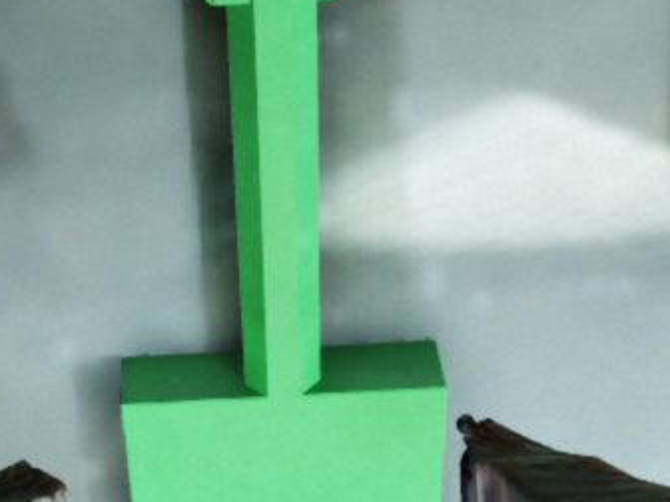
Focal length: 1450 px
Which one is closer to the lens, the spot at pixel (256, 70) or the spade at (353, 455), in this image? The spot at pixel (256, 70).
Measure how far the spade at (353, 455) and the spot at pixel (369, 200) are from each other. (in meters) 0.044 meters.
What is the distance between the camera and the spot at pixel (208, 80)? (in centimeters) 20.8 centimeters.
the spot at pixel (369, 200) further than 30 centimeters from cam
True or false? False.
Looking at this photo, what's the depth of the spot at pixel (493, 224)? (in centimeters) 22.9 centimeters.
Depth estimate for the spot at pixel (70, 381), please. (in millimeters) 240 millimeters.
